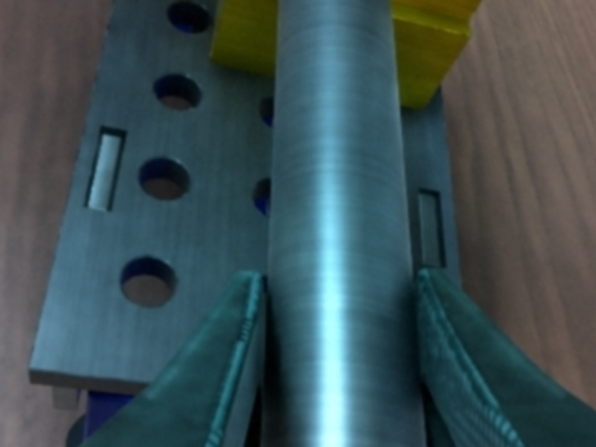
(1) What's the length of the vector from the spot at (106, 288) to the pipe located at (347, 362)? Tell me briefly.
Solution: roughly 0.065 m
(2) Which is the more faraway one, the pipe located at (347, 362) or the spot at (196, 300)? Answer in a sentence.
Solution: That's the spot at (196, 300).
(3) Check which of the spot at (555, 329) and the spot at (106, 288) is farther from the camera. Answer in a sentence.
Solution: The spot at (555, 329) is more distant.
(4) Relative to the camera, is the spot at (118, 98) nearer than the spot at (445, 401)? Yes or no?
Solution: No.
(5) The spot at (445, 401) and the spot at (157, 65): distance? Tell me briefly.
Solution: Around 0.114 m, point to point.
